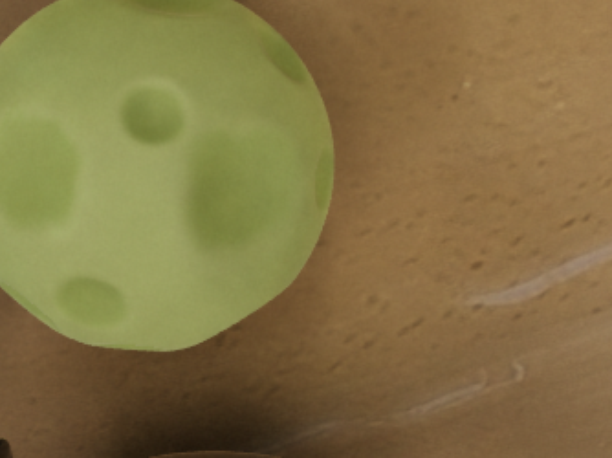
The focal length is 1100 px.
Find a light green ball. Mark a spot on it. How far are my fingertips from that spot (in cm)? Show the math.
Where the fingertips would meet: pixel (358, 419), depth: about 14.9 cm
Light green ball: pixel (207, 167), depth: about 16.7 cm
Ahead = object depth - fingertip depth = 16.7 - 14.9 = 1.8 cm
Right of the fingertips: about -2.3 cm
Down from the fingertips: about -3.3 cm
Distance = sqrt(ahead^2 + right^2 + down^2) = sqrt(1.8^2 + (-2.3)^2 + (-3.3)^2) = 4.4 cm
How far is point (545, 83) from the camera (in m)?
0.224
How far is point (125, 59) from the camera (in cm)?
16.7
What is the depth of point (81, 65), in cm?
16.7
